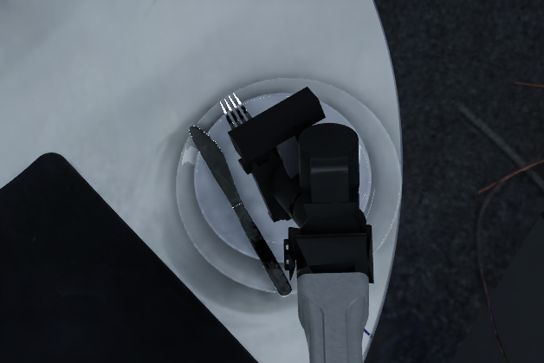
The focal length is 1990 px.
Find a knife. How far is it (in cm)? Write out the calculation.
Pixel: (229, 188)
Opposite edges: (196, 126), (290, 293)
Apparent size = √((290 - 196)² + (293 - 126)²) = 192 px
Physical size ≈ 21.1 cm
Depth = focal length · physical size / apparent size = 1990 · 21.1 / 192 = 218.7 cm
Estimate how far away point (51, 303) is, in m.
2.119
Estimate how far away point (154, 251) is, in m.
2.135
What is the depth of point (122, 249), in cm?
213.4
